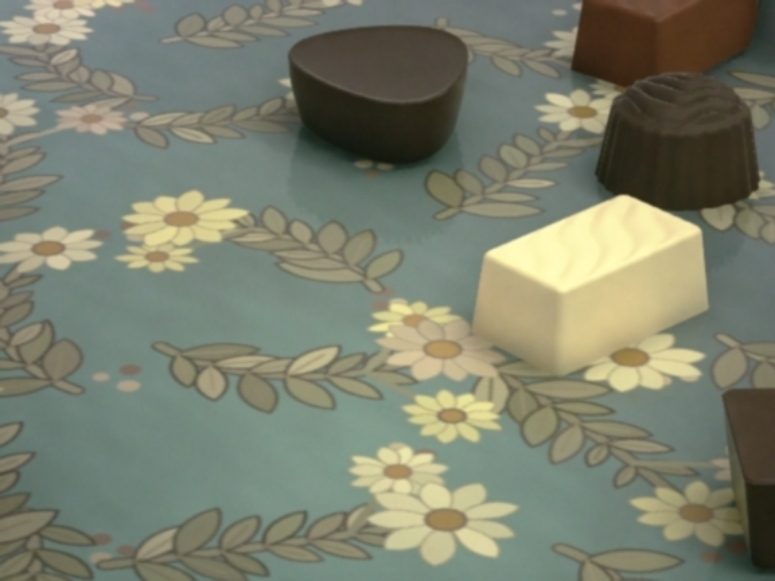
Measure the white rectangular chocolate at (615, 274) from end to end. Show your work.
Physical span ≈ 4.0 cm
Edge pixels: (475, 334), (702, 237)
Apparent span = √((702 - 475)² + (334 - 237)²) = 247 px
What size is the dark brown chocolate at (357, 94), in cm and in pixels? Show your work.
Physical span ≈ 3.1 cm
Edge pixels: (293, 94), (464, 94)
Apparent span = 464 - 293 = 171 px
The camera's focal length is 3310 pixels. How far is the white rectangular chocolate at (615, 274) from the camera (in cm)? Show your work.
Depth = focal length · physical span / apparent span = 3310 · 4.0 / 247 = 53.6 cm
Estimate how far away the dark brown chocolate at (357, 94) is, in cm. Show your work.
Depth = focal length · physical span / apparent span = 3310 · 3.1 / 171 = 60.0 cm
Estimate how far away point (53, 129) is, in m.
0.598
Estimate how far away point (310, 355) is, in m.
0.524
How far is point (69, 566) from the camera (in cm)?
46.8
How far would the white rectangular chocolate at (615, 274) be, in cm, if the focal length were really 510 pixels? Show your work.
Depth = focal length · physical span / apparent span = 510 · 4.0 / 247 = 8.3 cm
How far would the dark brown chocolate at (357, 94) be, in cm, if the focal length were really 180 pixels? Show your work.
Depth = focal length · physical span / apparent span = 180 · 3.1 / 171 = 3.3 cm
